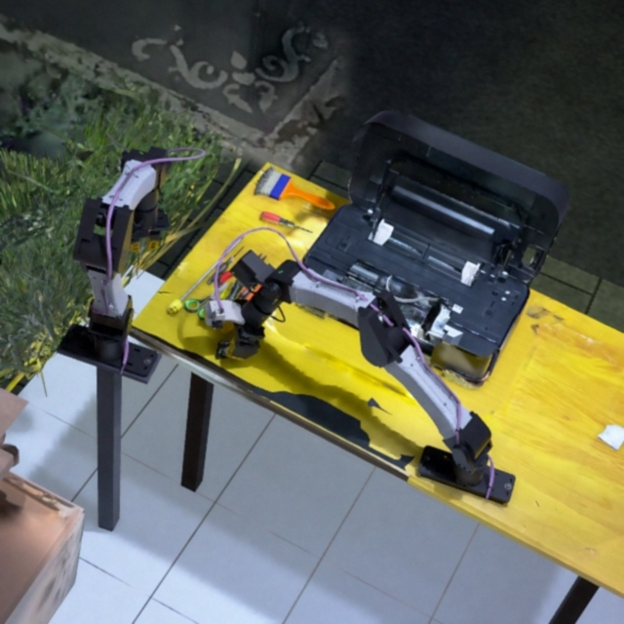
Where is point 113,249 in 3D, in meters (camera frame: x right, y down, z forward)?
(-0.371, -0.117, 2.353)

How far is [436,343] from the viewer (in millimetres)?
2768

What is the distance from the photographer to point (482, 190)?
2.797 metres

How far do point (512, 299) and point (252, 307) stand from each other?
0.592 meters

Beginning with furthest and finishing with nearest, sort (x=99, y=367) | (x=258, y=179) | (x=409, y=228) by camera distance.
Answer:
(x=258, y=179), (x=409, y=228), (x=99, y=367)

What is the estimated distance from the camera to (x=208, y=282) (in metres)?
2.852

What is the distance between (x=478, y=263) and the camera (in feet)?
9.314

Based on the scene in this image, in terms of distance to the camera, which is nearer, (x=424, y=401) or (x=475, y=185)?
(x=424, y=401)

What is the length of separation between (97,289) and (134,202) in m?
0.190

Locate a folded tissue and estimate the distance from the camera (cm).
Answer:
(613, 431), 274.2 cm

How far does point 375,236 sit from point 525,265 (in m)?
0.346

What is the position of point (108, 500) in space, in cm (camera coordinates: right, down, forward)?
(-50.5, 46.9, 313.1)

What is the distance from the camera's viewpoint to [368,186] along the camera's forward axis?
288.3 cm

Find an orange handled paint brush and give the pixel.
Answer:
[278, 192]

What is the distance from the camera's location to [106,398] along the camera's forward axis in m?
2.793

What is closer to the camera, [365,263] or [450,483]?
[450,483]

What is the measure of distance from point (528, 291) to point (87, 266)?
3.324ft

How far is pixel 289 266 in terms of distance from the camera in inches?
101.23

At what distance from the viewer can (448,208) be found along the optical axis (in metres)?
2.816
